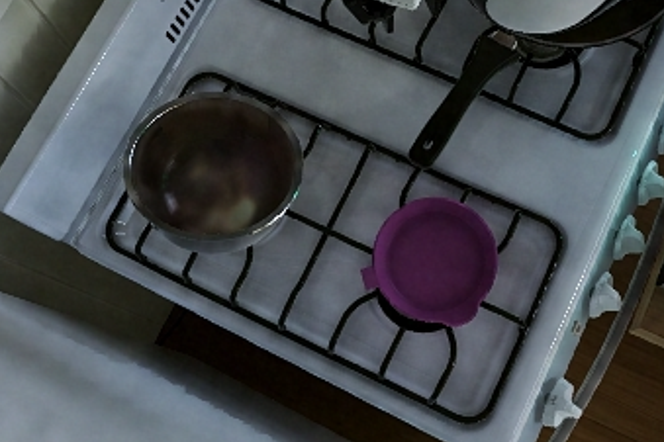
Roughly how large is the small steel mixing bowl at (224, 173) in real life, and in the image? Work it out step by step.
Real size ~ 17.3 cm
Endpoints: (155, 109), (273, 227)
Size in pixels = sqrt((273 - 155)**2 + (227 - 109)**2) = 167 px
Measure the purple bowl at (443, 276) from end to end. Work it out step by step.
Real size ~ 12.7 cm
Endpoints: (378, 231), (491, 287)
Size in pixels = sqrt((491 - 378)**2 + (287 - 231)**2) = 126 px
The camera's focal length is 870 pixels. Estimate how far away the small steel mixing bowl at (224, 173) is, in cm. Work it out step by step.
Distance from the camera = focal length * real size / size in pixels = 870 * 17.3 / 167 = 90.1 cm
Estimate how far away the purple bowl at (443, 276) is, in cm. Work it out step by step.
Distance from the camera = focal length * real size / size in pixels = 870 * 12.7 / 126 = 87.7 cm
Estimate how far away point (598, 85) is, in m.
1.002
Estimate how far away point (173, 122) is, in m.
0.909
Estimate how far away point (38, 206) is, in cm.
90.7
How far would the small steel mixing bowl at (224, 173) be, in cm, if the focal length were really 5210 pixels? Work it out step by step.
Distance from the camera = focal length * real size / size in pixels = 5210 * 17.3 / 167 = 539.7 cm
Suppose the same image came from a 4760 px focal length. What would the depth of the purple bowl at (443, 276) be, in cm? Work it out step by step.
Distance from the camera = focal length * real size / size in pixels = 4760 * 12.7 / 126 = 479.8 cm
